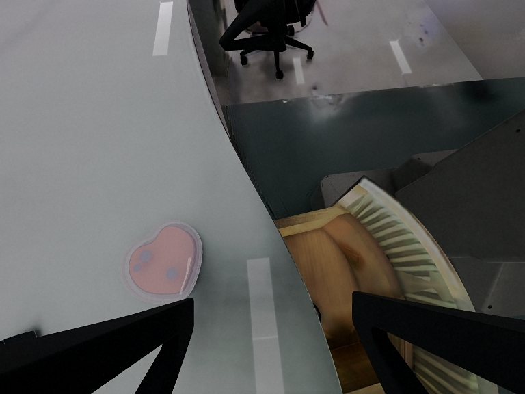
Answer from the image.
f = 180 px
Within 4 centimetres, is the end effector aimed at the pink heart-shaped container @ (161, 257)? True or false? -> False
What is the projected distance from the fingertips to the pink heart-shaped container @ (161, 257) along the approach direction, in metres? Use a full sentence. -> Depth-wise, along the approach, the pink heart-shaped container @ (161, 257) lies in front of the fingers by 0.040 metres.
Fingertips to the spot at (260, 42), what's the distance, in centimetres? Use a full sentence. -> Right now, the spot at (260, 42) is 28.2 centimetres from the gripper tips.
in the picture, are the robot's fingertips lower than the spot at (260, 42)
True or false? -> True.
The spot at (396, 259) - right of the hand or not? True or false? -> True
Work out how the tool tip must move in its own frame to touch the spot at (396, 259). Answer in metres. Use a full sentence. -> The hand-frame displacement from the fingertips to the spot at (396, 259) is 0.175 metres to the right, 0.035 metres down and 0.164 metres forward.
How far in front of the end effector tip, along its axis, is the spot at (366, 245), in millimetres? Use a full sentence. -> To be level with the spot at (366, 245), the gripper must still advance 191 millimetres.
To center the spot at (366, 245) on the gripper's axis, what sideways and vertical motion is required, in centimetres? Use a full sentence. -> To line the gripper up with the spot at (366, 245) in its own frame, it should move 15.0 centimetres to the right and 2.4 centimetres down.
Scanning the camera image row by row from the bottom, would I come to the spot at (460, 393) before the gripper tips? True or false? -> True.
